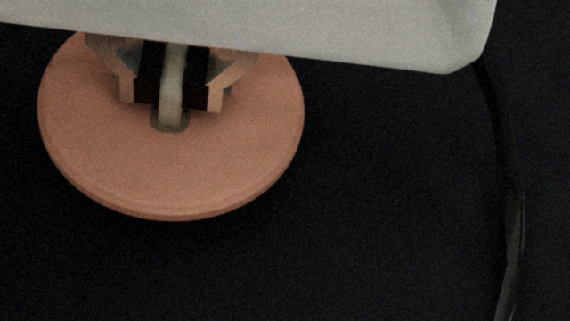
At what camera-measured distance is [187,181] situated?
1.308 ft

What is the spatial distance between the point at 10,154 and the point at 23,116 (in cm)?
1.9

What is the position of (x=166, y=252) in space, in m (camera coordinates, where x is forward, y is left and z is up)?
(0.421, 0.044, -0.034)

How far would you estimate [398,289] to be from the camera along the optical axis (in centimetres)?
42.2

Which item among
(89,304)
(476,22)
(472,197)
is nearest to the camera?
(476,22)

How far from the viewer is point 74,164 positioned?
39.8 cm

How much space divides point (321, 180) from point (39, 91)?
11.4 cm

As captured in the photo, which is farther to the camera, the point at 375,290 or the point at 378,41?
the point at 375,290

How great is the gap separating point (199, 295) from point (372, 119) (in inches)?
4.23

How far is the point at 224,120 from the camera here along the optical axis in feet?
1.363

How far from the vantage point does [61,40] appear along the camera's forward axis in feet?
1.549

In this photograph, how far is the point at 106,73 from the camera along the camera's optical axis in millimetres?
422

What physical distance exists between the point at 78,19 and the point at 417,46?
0.108 meters

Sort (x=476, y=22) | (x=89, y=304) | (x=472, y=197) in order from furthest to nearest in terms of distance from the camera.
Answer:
(x=472, y=197)
(x=89, y=304)
(x=476, y=22)

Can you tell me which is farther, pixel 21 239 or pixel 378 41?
pixel 21 239

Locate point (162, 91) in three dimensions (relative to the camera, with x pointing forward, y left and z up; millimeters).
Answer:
(399, 43, 24)

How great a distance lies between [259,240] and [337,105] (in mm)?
73

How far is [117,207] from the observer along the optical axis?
39.4cm

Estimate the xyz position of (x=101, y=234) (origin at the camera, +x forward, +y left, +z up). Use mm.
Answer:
(423, 68, -27)

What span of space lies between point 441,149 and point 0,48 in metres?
0.186

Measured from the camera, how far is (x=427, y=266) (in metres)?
0.429

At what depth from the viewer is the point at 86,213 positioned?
0.427m

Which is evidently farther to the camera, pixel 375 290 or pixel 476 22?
pixel 375 290
